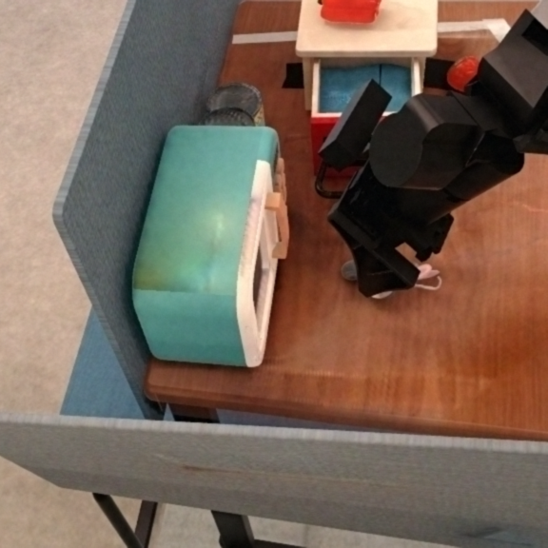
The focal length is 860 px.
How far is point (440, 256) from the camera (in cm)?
89.3
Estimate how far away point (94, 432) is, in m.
0.709
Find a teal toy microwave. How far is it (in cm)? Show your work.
Location: (201, 234)
Edges: (187, 361), (240, 126)
Span in the image = √((240 − 187)² + (361 − 126)²) = 241 px
Real span ≈ 23.3 cm
Depth = focal length × real span / span in the image = 860 × 23.3 / 241 = 83.1 cm
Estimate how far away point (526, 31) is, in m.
0.641
